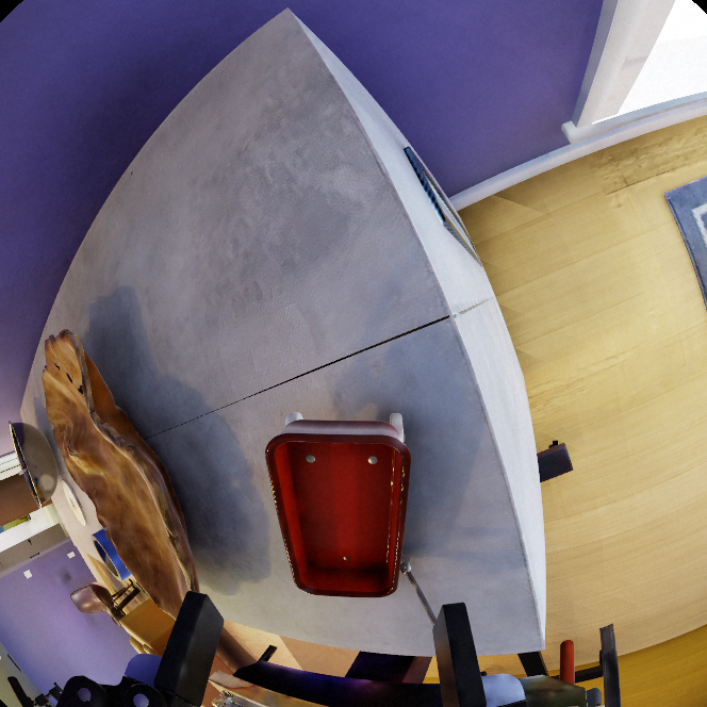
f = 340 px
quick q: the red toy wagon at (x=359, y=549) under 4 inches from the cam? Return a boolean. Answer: false
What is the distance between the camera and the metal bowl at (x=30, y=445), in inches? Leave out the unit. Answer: 16.8
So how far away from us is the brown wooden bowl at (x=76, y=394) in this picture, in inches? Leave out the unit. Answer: 10.4
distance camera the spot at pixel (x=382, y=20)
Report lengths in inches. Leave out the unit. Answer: 7.6
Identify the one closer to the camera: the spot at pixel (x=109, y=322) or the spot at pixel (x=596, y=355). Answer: spot at pixel (x=109, y=322)
